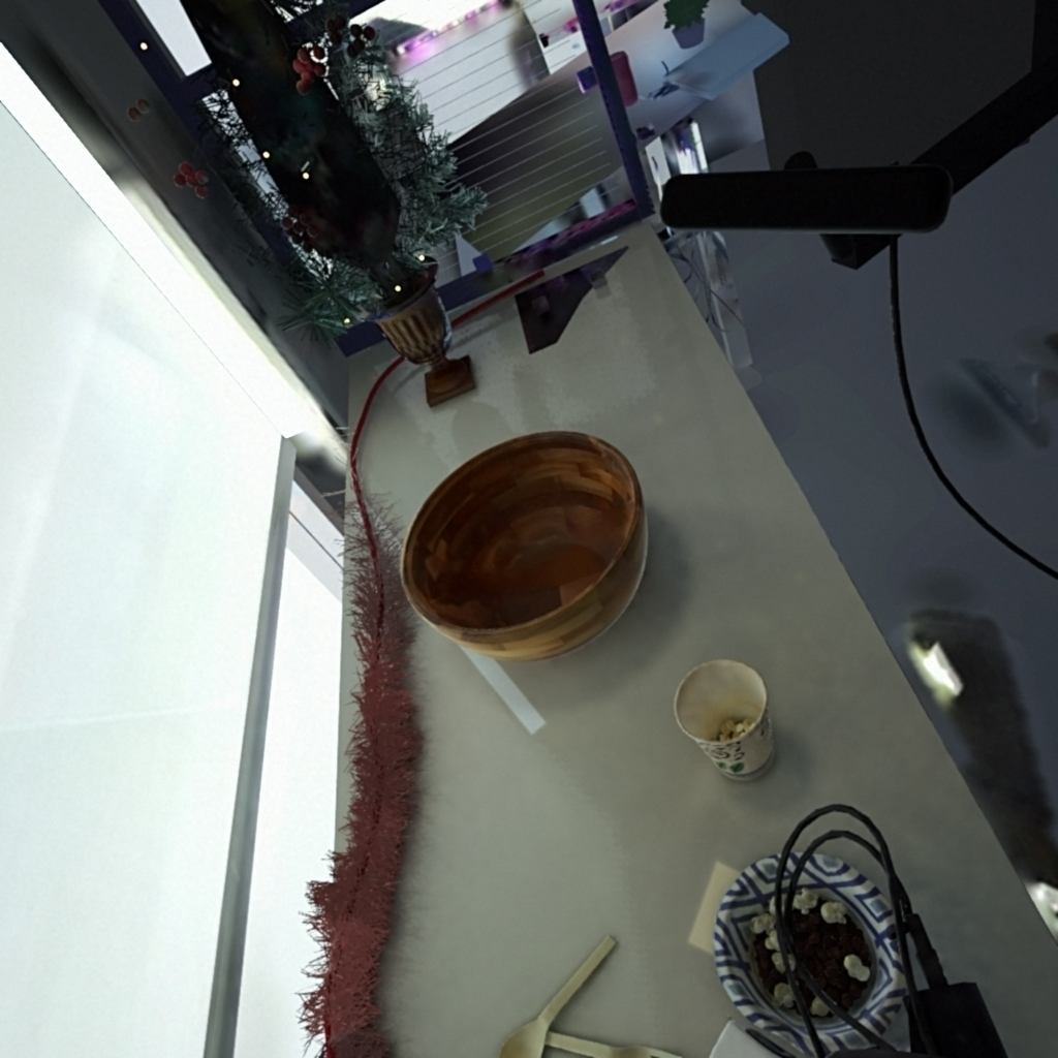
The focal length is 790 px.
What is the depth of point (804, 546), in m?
0.927
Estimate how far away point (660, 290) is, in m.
1.357
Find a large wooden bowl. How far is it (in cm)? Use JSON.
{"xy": [511, 591], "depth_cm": 103.8}
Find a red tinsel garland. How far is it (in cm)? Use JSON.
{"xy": [381, 754], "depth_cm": 92.8}
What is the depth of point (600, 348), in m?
1.319
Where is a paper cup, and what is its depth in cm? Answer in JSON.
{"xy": [745, 686], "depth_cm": 76.3}
